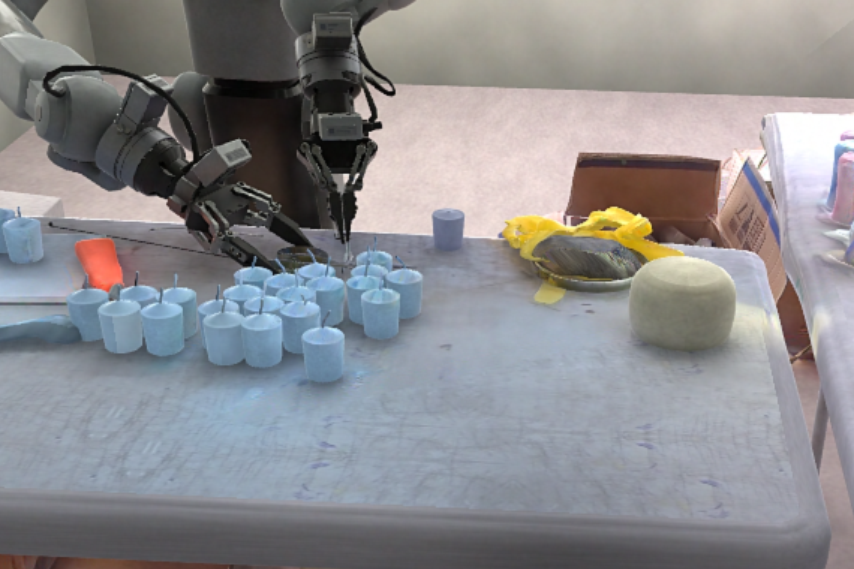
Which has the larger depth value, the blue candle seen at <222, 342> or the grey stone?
It would be the grey stone.
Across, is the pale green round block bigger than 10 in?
no
